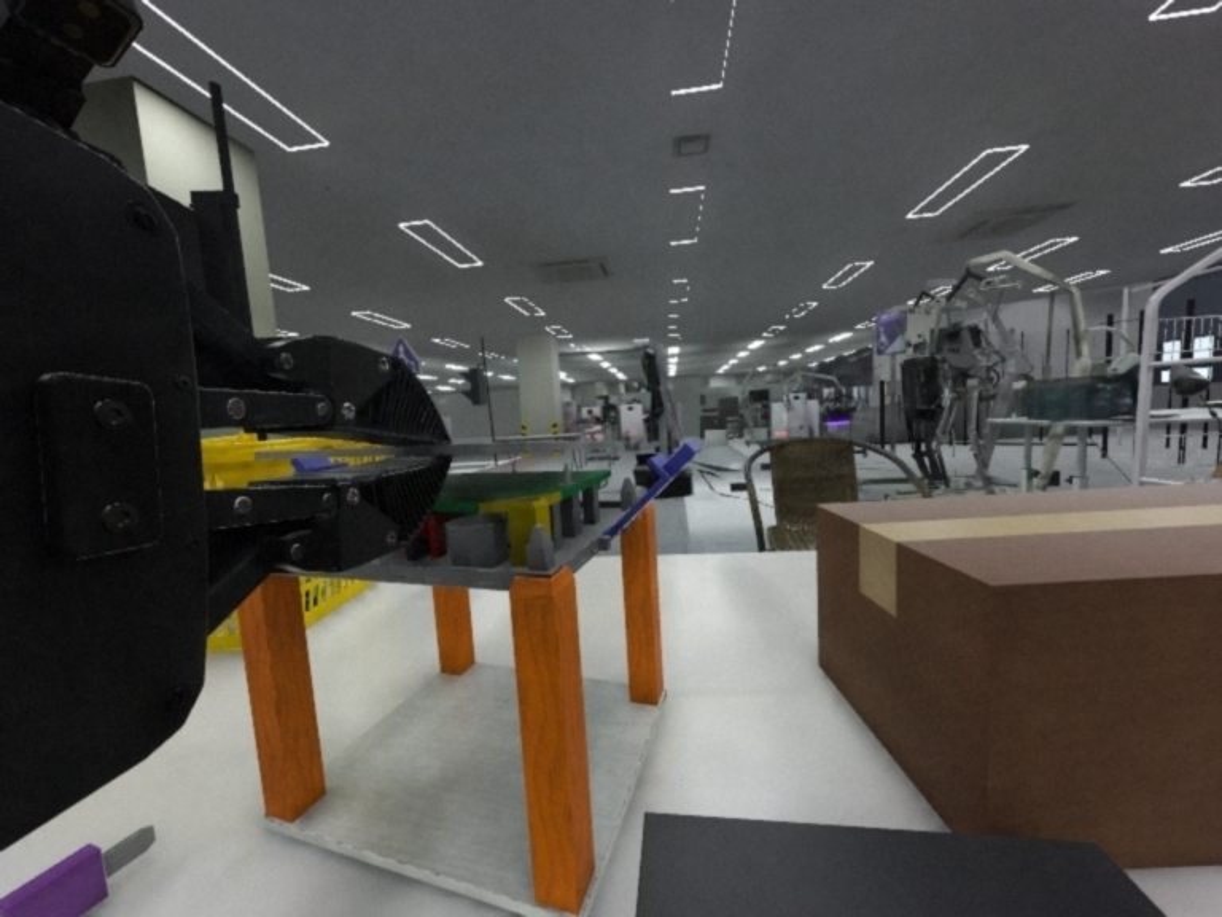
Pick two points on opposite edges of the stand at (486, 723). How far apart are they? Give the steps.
Physical size ≈ 21.6 cm
Opposite edges: (256, 750), (663, 704)
Size in the image = sqrt((663 - 256)^2 + (750 - 704)^2) = 410 px
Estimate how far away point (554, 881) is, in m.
0.18
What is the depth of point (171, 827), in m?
0.23
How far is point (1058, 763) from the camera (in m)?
0.18
